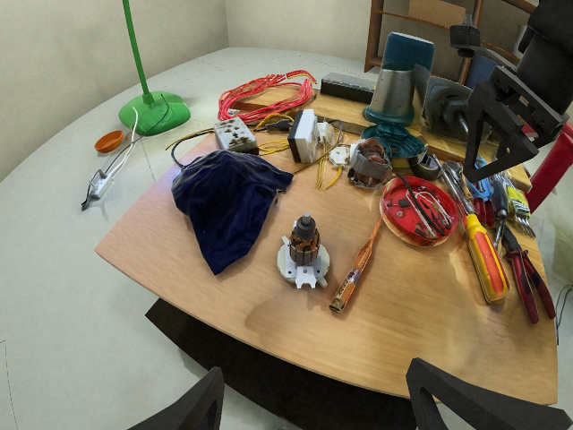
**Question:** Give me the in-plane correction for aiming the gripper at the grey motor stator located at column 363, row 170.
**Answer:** Right by 92 millimetres, up by 74 millimetres

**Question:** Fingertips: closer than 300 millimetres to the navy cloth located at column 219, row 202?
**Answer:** Yes

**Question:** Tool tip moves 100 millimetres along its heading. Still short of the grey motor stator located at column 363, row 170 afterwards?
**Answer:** Yes

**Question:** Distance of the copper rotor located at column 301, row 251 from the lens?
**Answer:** 225 millimetres

